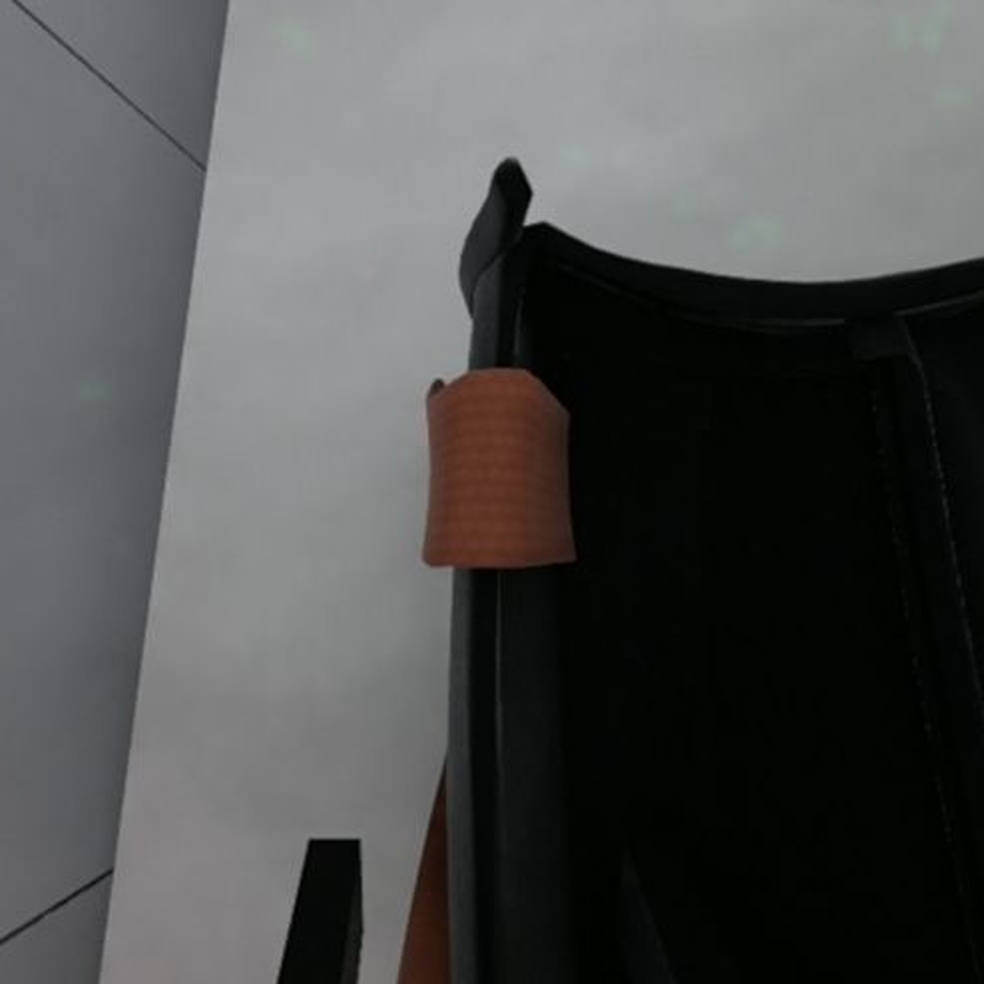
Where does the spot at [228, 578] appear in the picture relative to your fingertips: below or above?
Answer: above
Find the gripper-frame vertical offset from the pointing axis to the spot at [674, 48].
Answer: 7.7 inches up
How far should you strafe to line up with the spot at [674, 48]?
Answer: 3.9 inches to the right
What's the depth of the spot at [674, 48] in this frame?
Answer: ~10.0 inches
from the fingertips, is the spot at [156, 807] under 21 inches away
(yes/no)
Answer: yes
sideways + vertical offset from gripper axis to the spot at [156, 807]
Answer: 5.2 inches to the left, 5.4 inches down
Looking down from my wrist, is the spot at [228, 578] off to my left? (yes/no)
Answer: yes
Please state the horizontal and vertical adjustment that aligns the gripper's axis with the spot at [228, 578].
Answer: 4.1 inches to the left, 1.6 inches down
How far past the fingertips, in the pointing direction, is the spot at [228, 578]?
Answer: ~7.0 inches
